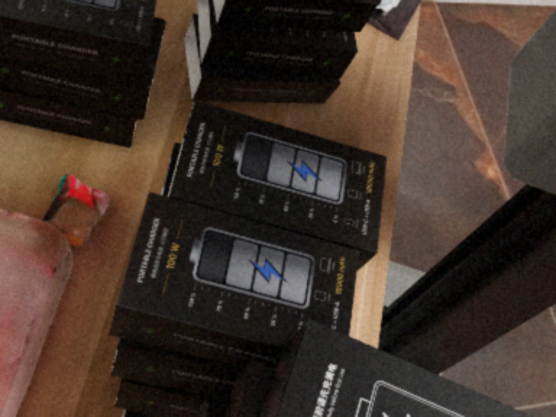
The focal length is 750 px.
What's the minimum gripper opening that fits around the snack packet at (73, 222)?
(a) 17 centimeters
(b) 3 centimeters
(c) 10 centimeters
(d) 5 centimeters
d

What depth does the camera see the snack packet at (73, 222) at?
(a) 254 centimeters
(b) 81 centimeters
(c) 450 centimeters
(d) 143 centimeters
b

